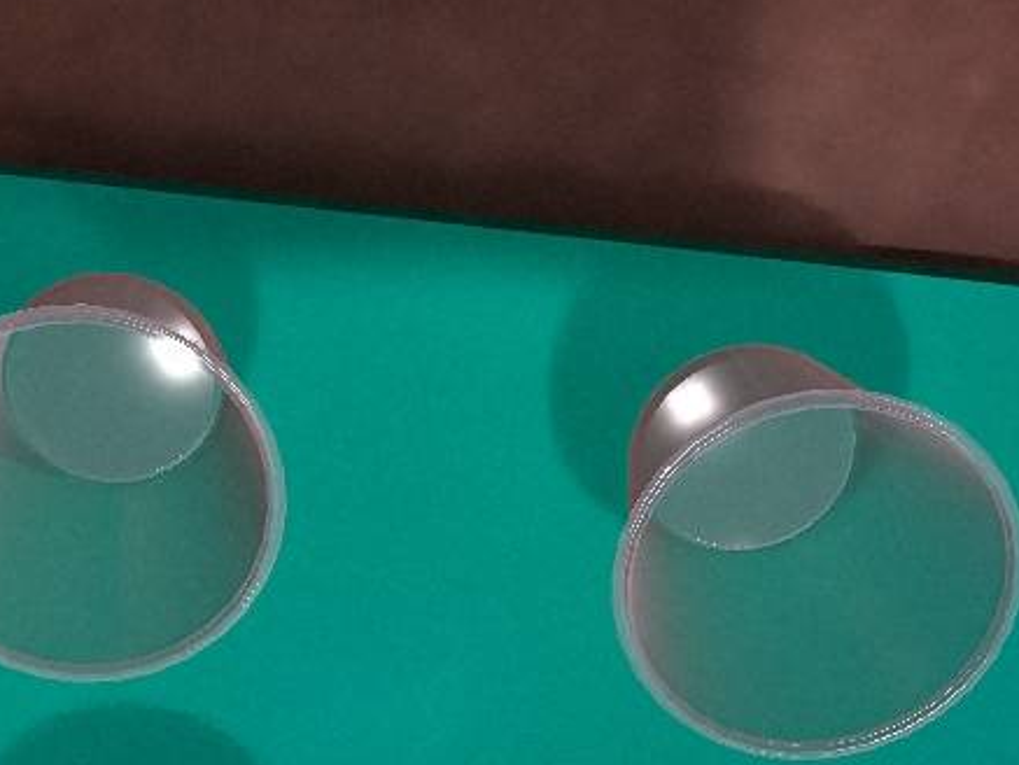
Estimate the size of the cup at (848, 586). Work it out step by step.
True span ≈ 4.0 cm
Edge pixels: (629, 491), (997, 651)
Span in pixels = √((997 − 629)² + (651 − 491)²) = 401 px
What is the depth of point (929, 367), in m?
0.225
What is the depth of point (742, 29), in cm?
21.8
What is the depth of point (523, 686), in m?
0.241
